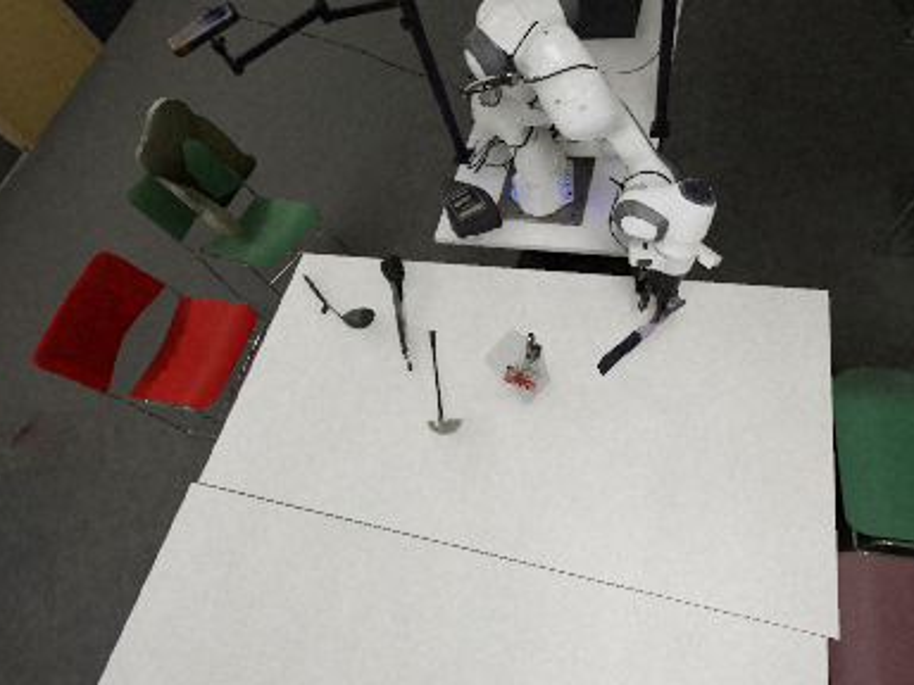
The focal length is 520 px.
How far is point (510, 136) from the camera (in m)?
1.285
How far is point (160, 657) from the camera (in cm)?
121.5
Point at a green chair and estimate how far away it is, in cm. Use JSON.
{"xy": [260, 243], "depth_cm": 214.8}
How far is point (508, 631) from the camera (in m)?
1.082
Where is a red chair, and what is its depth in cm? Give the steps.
Pixel: (94, 336)
Opposite edges: (124, 401), (173, 288)
Apparent size = sqrt((173 - 124)^2 + (401 - 288)^2) = 123 px
True size ≈ 48.1 cm
Depth = focal length * true size / apparent size = 520 * 48.1 / 123 = 203.3 cm
